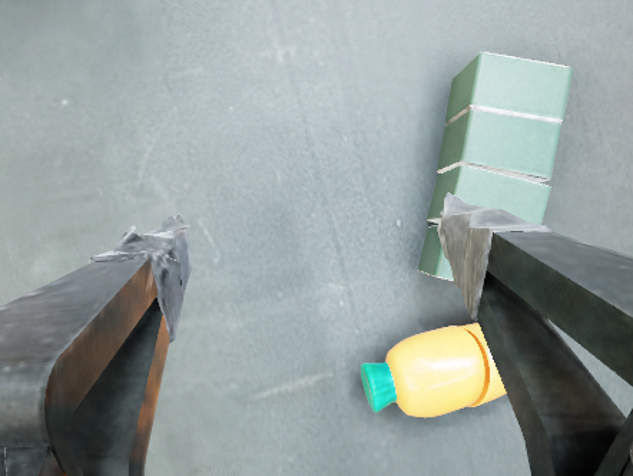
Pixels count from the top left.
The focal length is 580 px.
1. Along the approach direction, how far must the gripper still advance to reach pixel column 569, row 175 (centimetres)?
10.0 cm
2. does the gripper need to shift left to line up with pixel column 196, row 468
Yes
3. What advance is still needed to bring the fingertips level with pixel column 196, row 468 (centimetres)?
2.3 cm
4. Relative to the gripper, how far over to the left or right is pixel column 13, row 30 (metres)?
Left by 0.121 m
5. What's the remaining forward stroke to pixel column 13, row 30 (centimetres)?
14.5 cm
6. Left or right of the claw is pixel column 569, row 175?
Right
